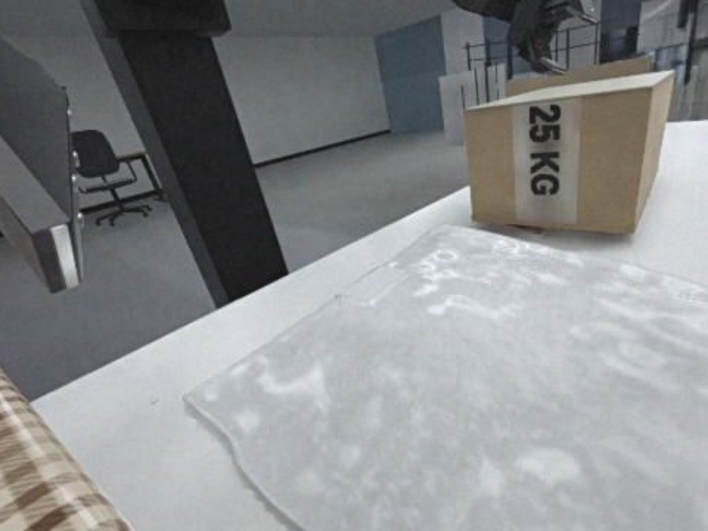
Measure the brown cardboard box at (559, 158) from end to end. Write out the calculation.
Actual size ≈ 18.7 cm
Edge pixels: (467, 166), (660, 151)
Size in pixels = √((660 - 467)² + (166 - 151)²) = 194 px
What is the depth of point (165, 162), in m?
0.69
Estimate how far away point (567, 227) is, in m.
0.31
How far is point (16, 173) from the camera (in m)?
0.07
